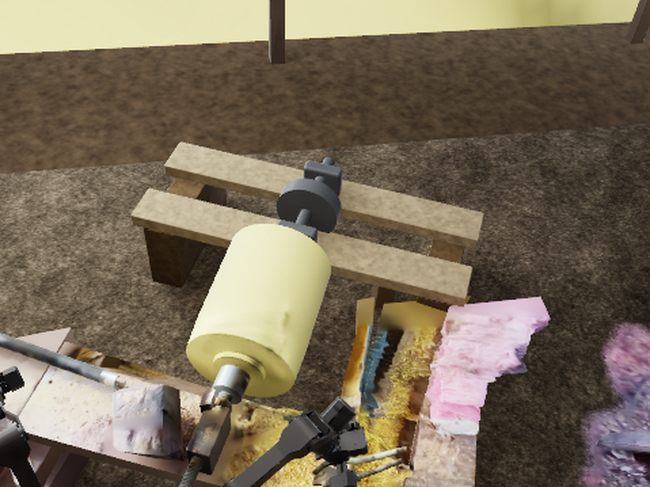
From the camera's point of view, is the spot at pixel (444, 337) or the rough block at pixel (151, 408) farther away?
the spot at pixel (444, 337)
Where along the depth axis is the spot at pixel (185, 205), counting from the camera?
about 2.77 meters
Estimate depth: the long dark tool handle at pixel (41, 352).
about 2.29 meters
Find the depth of the pink cloth at pixel (455, 376).
about 2.32 meters
Distance, the pink cloth at pixel (455, 376) to the long dark tool handle at pixel (41, 352)?
about 1.23 meters
